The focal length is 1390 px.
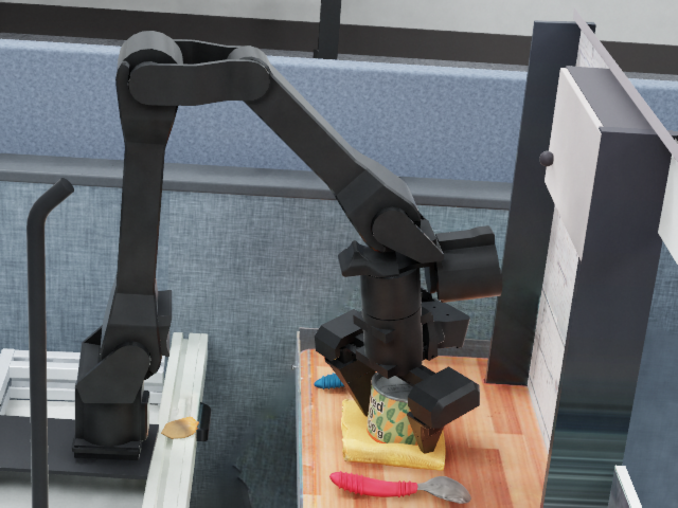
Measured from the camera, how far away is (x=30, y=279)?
42.67 inches

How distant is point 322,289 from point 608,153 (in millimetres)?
574

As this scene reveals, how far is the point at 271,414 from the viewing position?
1.648m

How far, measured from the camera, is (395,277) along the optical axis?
127.9cm

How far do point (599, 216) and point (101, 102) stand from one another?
2.171 ft

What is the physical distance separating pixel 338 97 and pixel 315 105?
2.7 cm

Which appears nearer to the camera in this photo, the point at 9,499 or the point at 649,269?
the point at 649,269

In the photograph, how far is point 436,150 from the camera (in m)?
1.572

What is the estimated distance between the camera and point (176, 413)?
1442mm

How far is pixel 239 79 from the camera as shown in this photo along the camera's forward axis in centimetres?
119.1

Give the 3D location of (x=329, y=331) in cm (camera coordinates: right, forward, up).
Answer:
(-0.9, 139.3, -7.8)

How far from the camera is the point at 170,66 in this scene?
116.2 cm

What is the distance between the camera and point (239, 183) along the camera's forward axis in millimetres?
1527

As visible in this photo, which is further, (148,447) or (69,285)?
(69,285)

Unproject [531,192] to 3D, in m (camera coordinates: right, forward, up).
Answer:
(0.199, 1.441, 0.064)

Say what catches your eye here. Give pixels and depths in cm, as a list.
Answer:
- yellow towel (360, 449): 135.9 cm
- red handled spoon (362, 485): 131.2 cm

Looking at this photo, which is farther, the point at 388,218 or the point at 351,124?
the point at 351,124

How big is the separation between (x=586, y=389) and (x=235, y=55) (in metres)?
0.413
